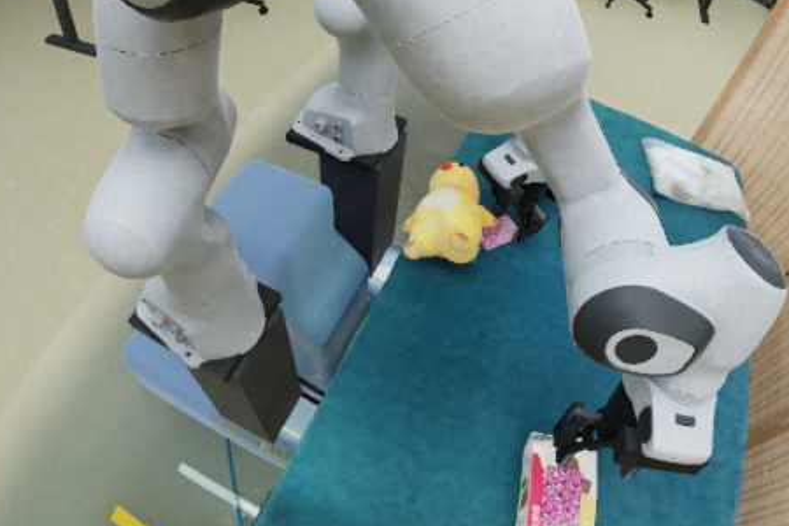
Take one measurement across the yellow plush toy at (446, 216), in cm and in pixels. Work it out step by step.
Physical size ≈ 11.9 cm
Edge pixels: (421, 202), (481, 237)
Size in the image = √((481 - 421)² + (237 - 202)²) = 69 px
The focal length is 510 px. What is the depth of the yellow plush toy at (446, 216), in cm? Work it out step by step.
Distance from the camera = focal length · physical size / size in the image = 510 · 11.9 / 69 = 88.0 cm
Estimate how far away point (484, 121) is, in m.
0.27
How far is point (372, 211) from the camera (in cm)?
112.6
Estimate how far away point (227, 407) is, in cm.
95.5
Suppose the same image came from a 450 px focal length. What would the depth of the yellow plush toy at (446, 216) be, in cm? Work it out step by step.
Distance from the camera = focal length · physical size / size in the image = 450 · 11.9 / 69 = 77.6 cm
